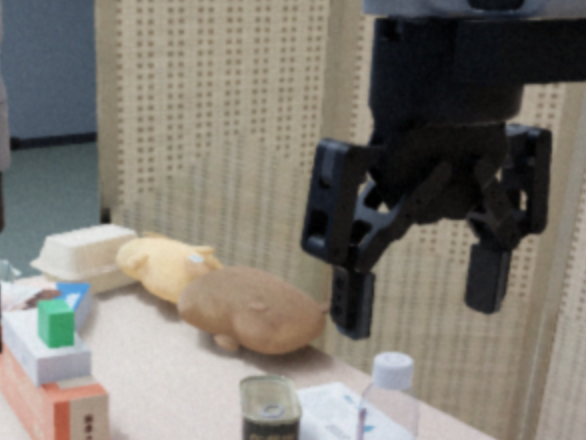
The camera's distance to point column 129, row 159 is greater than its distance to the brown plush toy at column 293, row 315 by 0.52 metres.
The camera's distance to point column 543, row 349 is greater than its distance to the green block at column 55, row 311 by 1.03 metres.
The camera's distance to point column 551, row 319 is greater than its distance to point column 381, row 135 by 1.42 metres.
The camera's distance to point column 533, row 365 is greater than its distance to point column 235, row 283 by 0.77 metres.
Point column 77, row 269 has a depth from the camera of 1.33 metres.
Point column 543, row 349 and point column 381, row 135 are 1.55 metres apart.
